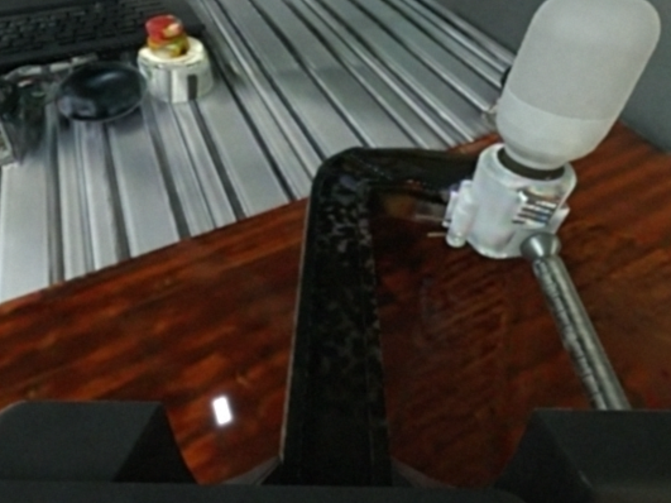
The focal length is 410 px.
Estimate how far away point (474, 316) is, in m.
0.242
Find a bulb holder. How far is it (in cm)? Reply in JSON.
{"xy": [492, 205], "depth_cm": 20.8}
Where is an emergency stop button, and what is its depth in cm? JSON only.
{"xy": [173, 57], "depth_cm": 36.0}
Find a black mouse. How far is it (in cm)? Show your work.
Pixel: (121, 81)
Edges: (101, 62), (101, 122)
Size in the image = 122 − 62 = 60 px
Physical size ≈ 5.0 cm
Depth = focal length × physical size / size in the image = 410 × 5.0 / 60 = 34.2 cm
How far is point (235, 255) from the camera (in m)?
0.268
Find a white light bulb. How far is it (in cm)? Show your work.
Pixel: (560, 94)
Edges: (518, 53), (622, 108)
Size in the image = √((622 − 518)² + (108 − 53)²) = 118 px
Physical size ≈ 4.7 cm
Depth = focal length × physical size / size in the image = 410 × 4.7 / 118 = 16.3 cm
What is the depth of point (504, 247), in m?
0.221
